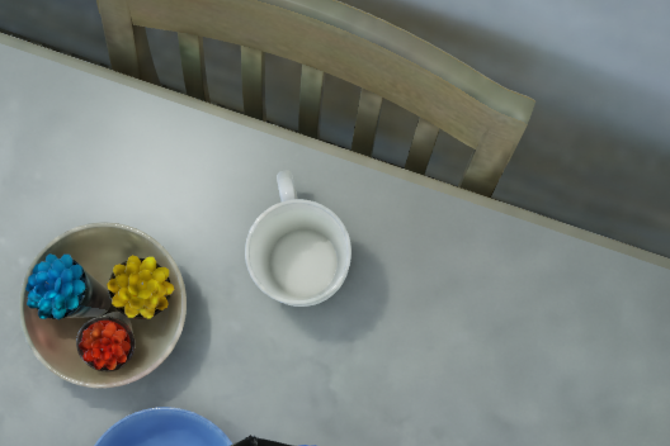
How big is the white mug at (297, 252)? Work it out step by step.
Physical span ≈ 9.5 cm
Edges: (275, 298), (322, 204)
Span in pixels = √((322 − 275)² + (298 − 204)²) = 105 px
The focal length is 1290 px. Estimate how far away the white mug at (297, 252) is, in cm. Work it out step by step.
Depth = focal length × physical span ÷ span in pixels = 1290 × 9.5 ÷ 105 = 116.7 cm
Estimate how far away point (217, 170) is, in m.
1.282
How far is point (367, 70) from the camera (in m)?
1.211
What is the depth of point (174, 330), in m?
1.216
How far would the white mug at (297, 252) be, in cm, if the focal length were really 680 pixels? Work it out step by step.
Depth = focal length × physical span ÷ span in pixels = 680 × 9.5 ÷ 105 = 61.5 cm
